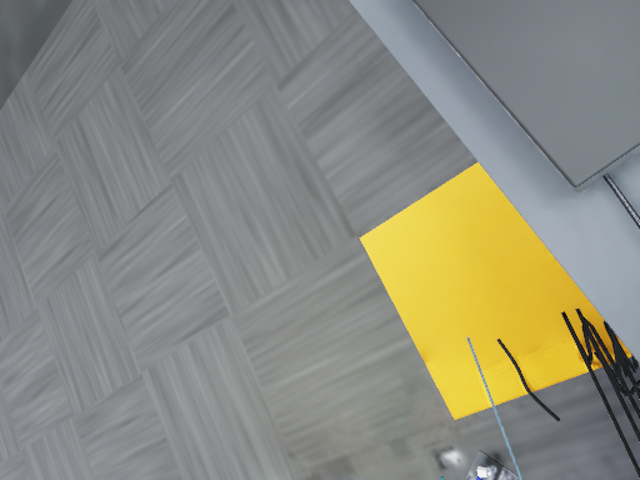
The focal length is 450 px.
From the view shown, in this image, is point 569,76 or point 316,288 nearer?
point 569,76

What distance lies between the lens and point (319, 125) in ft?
4.856

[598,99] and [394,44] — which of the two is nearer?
[598,99]

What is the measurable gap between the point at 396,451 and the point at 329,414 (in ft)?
0.810

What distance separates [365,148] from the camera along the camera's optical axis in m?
1.400

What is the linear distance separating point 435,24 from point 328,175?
103.5 cm

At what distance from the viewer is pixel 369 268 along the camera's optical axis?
55.52 inches

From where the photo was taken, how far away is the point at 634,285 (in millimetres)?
437

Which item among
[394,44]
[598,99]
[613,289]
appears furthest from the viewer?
[394,44]

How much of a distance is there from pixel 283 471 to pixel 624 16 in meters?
1.653

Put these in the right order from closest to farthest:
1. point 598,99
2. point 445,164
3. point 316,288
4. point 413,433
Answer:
point 598,99 < point 445,164 < point 413,433 < point 316,288

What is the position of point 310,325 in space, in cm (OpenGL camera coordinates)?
(-3.2, -29.0, -153.0)

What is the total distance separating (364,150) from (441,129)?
24.4 centimetres

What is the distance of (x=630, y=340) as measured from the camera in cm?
44.0

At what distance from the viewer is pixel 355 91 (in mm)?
1409

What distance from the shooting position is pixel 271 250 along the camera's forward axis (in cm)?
159.9

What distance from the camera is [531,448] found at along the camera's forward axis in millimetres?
1193

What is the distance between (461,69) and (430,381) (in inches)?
40.51

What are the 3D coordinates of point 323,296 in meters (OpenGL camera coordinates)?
(0.010, -0.189, -1.500)

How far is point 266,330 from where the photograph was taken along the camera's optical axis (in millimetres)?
1626

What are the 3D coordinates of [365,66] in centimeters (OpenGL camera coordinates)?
(14.0, 53.3, -138.8)

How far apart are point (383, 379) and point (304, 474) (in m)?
0.486

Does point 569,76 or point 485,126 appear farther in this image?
point 485,126
